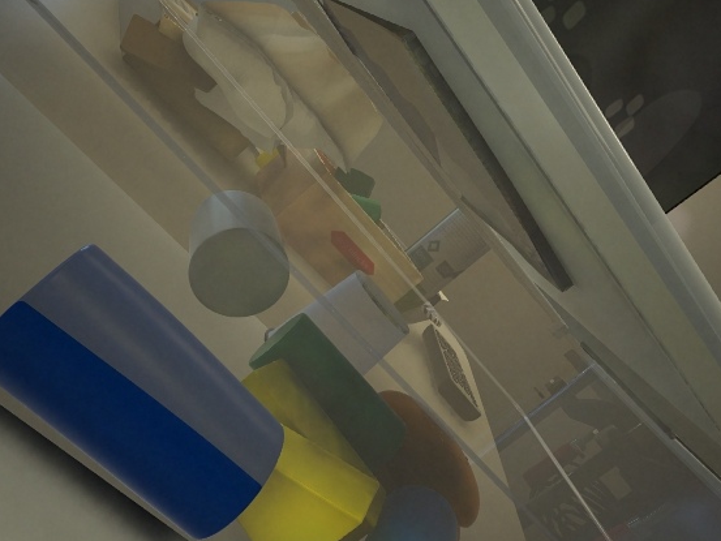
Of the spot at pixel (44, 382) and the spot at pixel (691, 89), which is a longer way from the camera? spot at pixel (691, 89)
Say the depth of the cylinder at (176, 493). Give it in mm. 109
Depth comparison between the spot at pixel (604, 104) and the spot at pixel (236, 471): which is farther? spot at pixel (604, 104)
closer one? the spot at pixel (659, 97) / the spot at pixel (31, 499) spot at pixel (31, 499)
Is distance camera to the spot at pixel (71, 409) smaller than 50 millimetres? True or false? False
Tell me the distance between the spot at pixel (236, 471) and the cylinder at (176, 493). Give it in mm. 12
